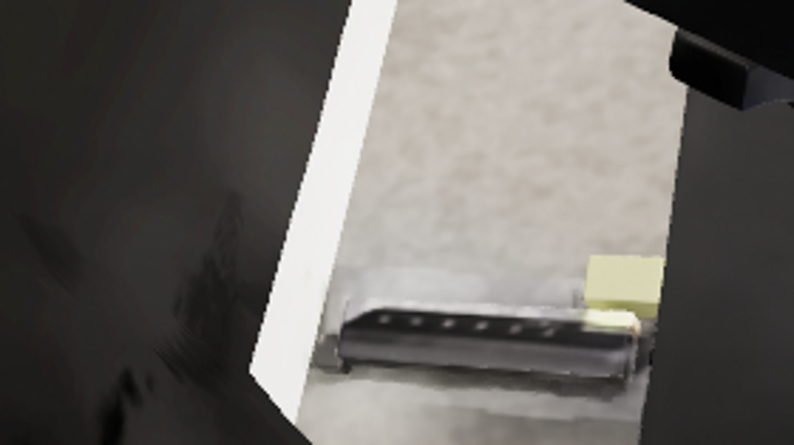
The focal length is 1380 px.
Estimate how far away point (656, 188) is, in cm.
152.5
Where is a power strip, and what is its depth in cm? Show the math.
Location: (540, 335)
Opposite edges: (476, 373), (479, 303)
Span in pixels = sqrt((479 - 476)^2 + (373 - 303)^2) = 70 px
Physical span: about 7.8 cm
Distance from the camera = focal length * physical span / span in pixels = 1380 * 7.8 / 70 = 153.8 cm
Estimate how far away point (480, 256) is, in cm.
157.2
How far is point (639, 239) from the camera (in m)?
1.509
